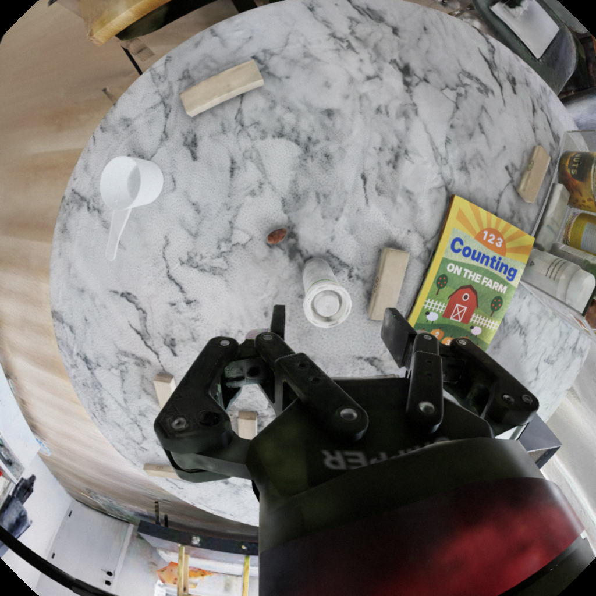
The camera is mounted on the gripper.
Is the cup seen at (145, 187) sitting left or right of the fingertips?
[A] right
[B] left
[B]
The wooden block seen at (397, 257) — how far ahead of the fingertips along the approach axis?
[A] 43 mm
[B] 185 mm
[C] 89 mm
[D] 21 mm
[C]
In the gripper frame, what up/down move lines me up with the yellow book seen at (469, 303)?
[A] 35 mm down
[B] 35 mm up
[A]
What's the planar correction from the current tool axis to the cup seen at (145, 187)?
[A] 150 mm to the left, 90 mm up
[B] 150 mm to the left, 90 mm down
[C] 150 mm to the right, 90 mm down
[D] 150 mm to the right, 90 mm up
[A]
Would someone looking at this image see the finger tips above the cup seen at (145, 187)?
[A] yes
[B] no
[B]
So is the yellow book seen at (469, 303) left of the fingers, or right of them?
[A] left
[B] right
[B]
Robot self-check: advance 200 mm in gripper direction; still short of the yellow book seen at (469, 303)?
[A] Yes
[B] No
[B]
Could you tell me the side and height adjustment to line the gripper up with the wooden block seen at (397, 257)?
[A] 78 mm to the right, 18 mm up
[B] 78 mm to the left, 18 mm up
[A]
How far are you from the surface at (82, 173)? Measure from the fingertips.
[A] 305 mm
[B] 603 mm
[A]
